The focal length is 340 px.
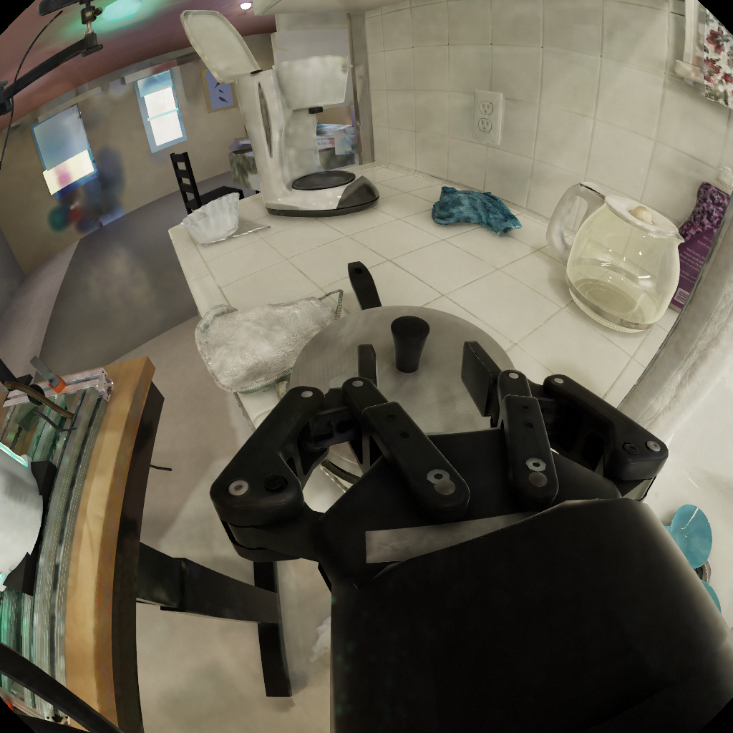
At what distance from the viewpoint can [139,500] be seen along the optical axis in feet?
1.221

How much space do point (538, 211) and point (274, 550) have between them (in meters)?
0.712

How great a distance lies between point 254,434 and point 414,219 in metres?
0.568

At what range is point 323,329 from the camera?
0.835ft

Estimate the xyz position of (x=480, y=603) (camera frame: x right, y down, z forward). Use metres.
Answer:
(0.014, 0.029, 0.033)

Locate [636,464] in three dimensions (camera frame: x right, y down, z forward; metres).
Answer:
(0.080, 0.029, 0.076)

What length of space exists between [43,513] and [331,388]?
1.353 feet

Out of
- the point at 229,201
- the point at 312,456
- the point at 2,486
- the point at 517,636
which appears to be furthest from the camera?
the point at 229,201

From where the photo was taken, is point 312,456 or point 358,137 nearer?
point 312,456

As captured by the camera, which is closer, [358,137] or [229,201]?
[229,201]

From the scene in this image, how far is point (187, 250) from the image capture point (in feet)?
1.874

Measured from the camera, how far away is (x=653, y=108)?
27.1 centimetres

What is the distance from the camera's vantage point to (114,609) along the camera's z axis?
24.3cm

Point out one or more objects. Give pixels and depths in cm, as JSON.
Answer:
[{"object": "glass coffee carafe", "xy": [619, 275], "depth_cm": 28.9}, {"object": "blue cloth", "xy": [457, 209], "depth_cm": 52.6}, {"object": "grey cloth", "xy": [249, 333], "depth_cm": 34.4}, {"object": "pot", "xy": [369, 290], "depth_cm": 32.5}, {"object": "white paper filter", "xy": [223, 209], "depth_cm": 53.7}, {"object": "coffee maker", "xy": [268, 94], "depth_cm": 44.2}]

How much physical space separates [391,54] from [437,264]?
2.160ft

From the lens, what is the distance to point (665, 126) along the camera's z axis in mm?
272

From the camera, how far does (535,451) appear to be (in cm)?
7.9

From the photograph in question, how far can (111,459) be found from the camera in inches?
13.34
